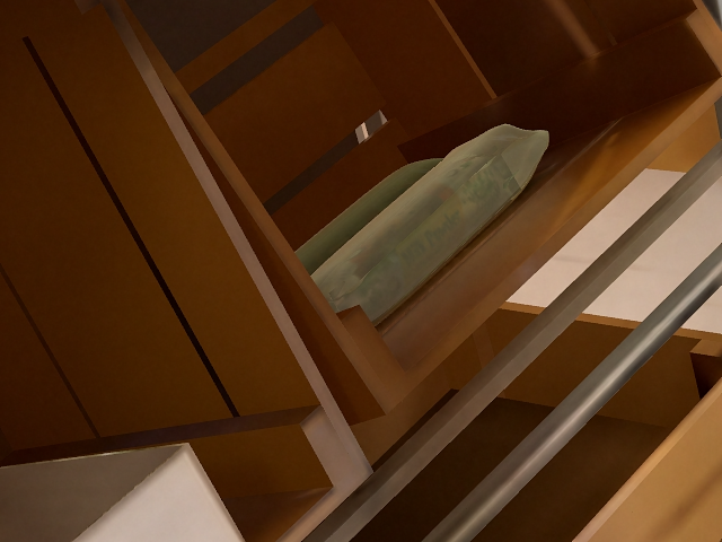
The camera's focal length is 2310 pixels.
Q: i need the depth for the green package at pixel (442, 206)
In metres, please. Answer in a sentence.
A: Along the camera's viewing axis, the green package at pixel (442, 206) is 1.71 m out.
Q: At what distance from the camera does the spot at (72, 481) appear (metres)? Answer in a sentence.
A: Looking through the camera, the spot at (72, 481) is about 1.48 m away.
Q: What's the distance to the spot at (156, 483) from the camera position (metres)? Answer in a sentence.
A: The spot at (156, 483) sits 1.36 m from the camera.
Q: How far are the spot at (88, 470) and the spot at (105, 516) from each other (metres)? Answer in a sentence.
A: The real-world distance between the spot at (88, 470) and the spot at (105, 516) is approximately 0.13 m.
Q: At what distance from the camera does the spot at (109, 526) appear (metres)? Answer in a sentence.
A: The range from the camera to the spot at (109, 526) is 1.33 m.
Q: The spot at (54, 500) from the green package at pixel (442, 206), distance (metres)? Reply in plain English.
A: Straight-line distance, the spot at (54, 500) to the green package at pixel (442, 206): 0.39 m.
